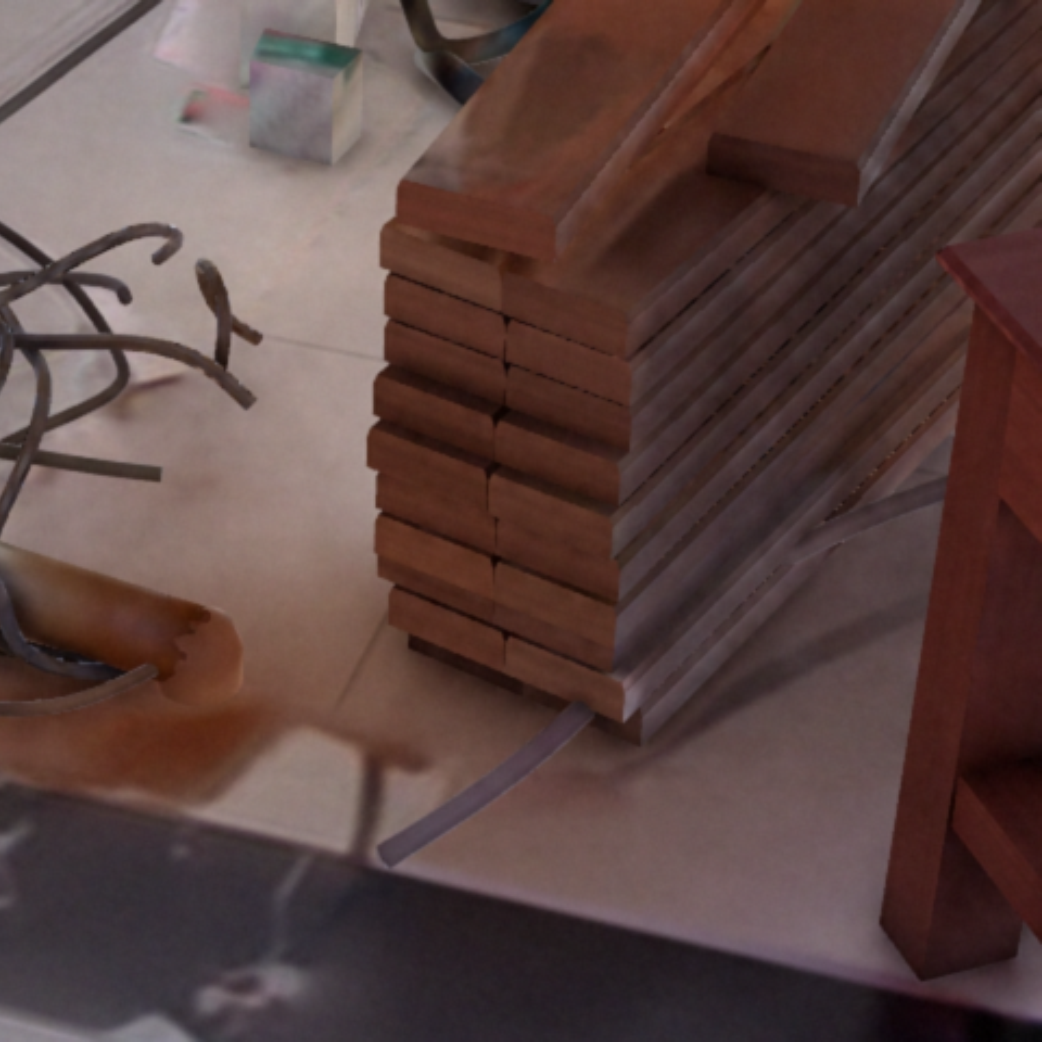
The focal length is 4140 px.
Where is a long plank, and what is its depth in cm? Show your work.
Pixel: (815, 146)
Edge pixels: (772, 44), (907, 125)
Size in pixels = √((907 − 772)² + (125 − 44)²) = 157 px
Actual size ≈ 6.1 cm
Distance from the camera = focal length × actual size / size in pixels = 4140 × 6.1 / 157 = 160.9 cm
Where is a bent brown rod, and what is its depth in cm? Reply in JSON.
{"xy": [207, 268], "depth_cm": 168.8}
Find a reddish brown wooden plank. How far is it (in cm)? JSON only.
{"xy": [585, 135], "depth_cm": 148.1}
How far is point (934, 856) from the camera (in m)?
1.424
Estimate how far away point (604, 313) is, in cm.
146.0
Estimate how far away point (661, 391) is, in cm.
149.0
